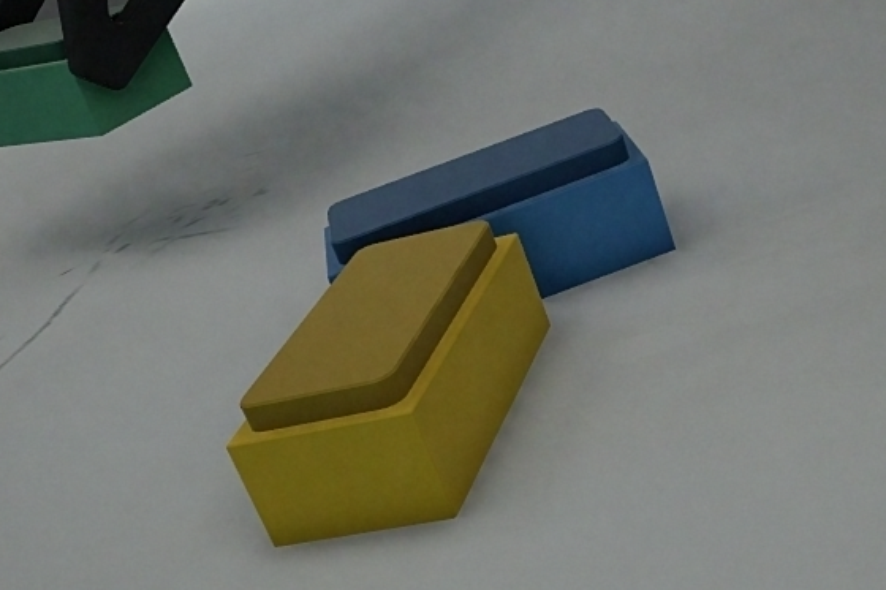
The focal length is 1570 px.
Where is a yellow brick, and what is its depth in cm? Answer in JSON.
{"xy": [347, 388], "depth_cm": 22.9}
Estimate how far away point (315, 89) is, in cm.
52.5
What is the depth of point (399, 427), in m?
0.23
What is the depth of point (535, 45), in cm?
48.2
